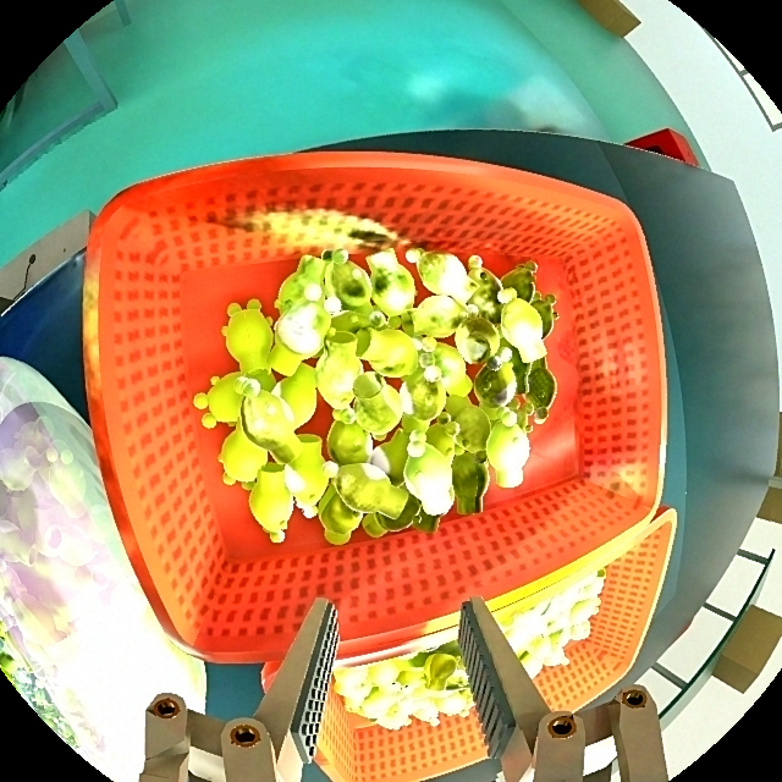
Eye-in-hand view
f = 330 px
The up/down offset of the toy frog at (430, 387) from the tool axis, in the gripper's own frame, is 8.3 centimetres up.
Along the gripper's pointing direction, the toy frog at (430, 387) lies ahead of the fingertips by 11.0 centimetres.
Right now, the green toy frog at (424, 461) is 11.0 centimetres from the gripper tips.
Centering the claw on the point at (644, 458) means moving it 22.1 centimetres to the right and 2.1 centimetres up.
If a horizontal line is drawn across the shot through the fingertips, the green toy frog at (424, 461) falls above it.
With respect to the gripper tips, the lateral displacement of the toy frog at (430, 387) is 2.2 centimetres to the right.
